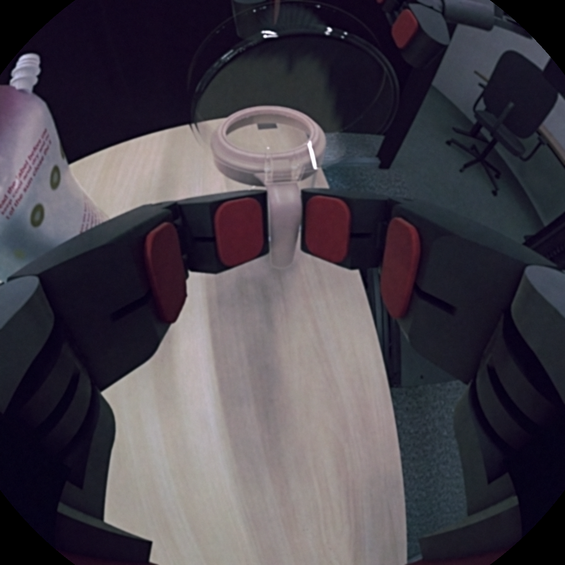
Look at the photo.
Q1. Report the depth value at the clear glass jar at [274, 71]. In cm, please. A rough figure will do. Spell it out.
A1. Five centimetres.

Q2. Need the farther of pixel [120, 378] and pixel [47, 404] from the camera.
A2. Pixel [120, 378].

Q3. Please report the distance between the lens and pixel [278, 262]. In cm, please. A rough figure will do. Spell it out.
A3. Seventeen centimetres.

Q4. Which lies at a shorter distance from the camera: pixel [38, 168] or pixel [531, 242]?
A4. Pixel [38, 168].

